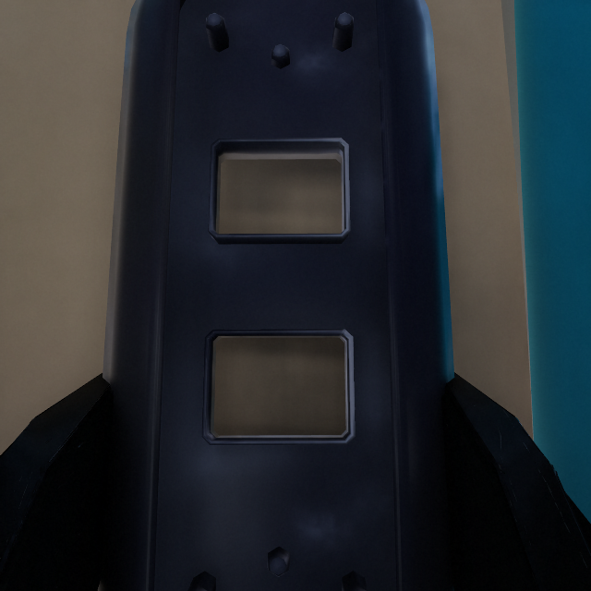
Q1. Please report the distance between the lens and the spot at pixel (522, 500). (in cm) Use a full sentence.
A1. The distance between the lens and the spot at pixel (522, 500) is 5.9 centimeters.

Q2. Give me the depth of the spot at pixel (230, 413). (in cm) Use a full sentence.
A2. The z-distance from the camera to the spot at pixel (230, 413) is 12.5 centimeters.

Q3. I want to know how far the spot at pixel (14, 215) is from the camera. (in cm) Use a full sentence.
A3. The estimated depth of the spot at pixel (14, 215) from the camera is 13.6 centimeters.

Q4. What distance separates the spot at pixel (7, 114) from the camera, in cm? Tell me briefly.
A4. The depth at the spot at pixel (7, 114) is 14.2 centimeters.

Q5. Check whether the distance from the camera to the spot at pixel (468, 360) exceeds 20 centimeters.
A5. No.

